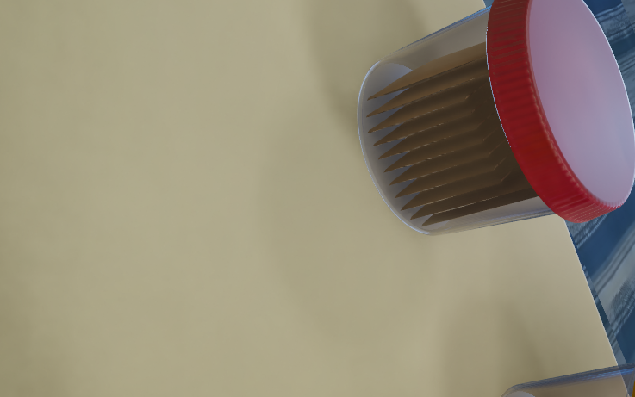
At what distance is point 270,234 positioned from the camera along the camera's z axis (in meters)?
0.311

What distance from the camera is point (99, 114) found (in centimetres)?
26.6

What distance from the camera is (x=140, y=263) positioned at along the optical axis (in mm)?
265

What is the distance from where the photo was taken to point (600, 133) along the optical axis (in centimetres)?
34.5

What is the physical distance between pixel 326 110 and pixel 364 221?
0.146 feet

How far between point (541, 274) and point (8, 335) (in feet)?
0.970

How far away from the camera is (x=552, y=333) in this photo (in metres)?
0.452

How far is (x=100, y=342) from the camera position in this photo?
24.8 centimetres

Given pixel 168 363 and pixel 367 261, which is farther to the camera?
pixel 367 261

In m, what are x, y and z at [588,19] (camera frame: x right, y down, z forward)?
(0.106, -0.070, 0.364)

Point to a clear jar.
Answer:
[439,189]

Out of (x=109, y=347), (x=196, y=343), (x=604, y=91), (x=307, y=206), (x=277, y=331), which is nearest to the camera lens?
(x=109, y=347)

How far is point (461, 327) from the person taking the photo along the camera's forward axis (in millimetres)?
389

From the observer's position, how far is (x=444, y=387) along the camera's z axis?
36.9 cm

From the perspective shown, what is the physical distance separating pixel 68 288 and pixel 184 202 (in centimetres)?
5.2

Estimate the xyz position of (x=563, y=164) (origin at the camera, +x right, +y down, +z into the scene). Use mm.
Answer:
(83, -12, 314)

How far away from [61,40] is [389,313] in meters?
0.160
